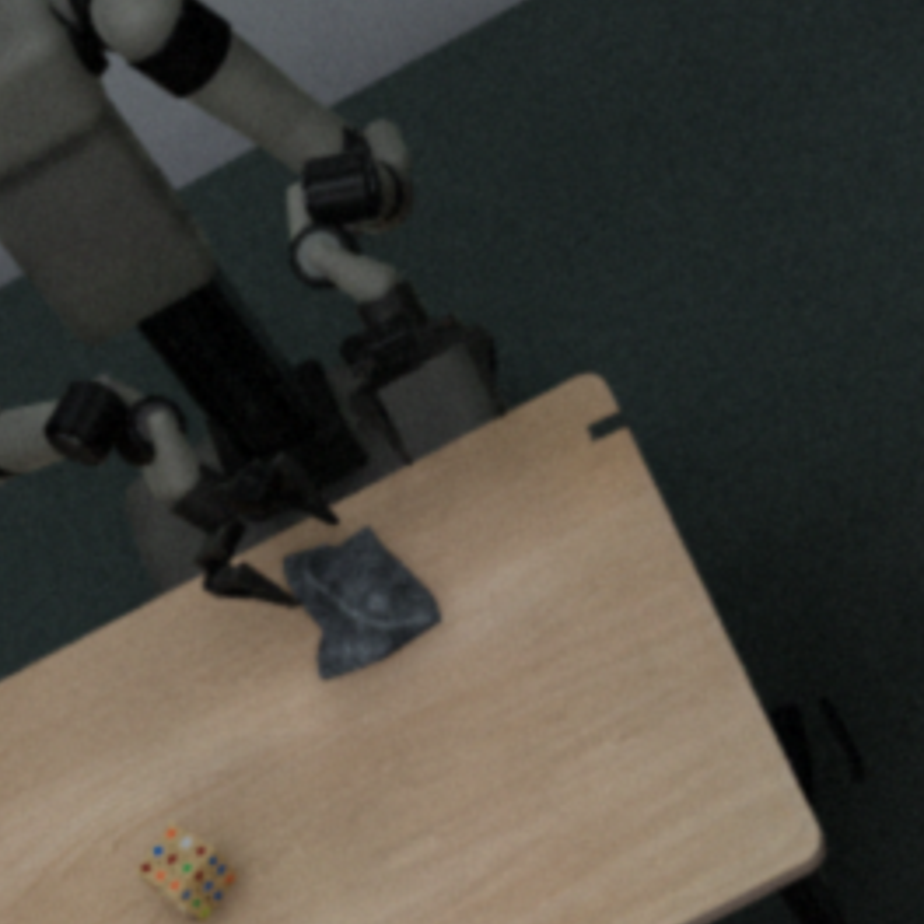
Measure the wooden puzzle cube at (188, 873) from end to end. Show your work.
Physical span ≈ 7.8 cm
Endpoints: (153, 847), (222, 899)
Apparent span = √((222 - 153)² + (899 - 847)²) = 86 px
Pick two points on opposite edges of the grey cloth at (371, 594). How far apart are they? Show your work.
Physical span ≈ 10.9 cm
Endpoints: (312, 616), (418, 577)
Apparent span = √((418 - 312)² + (616 - 577)²) = 113 px
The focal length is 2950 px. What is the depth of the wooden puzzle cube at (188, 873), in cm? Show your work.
Depth = focal length · physical span / apparent span = 2950 · 7.8 / 86 = 267.6 cm
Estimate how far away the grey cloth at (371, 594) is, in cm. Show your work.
Depth = focal length · physical span / apparent span = 2950 · 10.9 / 113 = 284.6 cm
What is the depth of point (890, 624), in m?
3.36
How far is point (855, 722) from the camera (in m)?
3.31
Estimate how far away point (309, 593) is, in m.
2.80
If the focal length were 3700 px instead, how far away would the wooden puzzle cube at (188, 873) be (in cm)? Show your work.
Depth = focal length · physical span / apparent span = 3700 · 7.8 / 86 = 335.6 cm
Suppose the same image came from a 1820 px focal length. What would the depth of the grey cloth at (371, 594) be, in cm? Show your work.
Depth = focal length · physical span / apparent span = 1820 · 10.9 / 113 = 175.6 cm
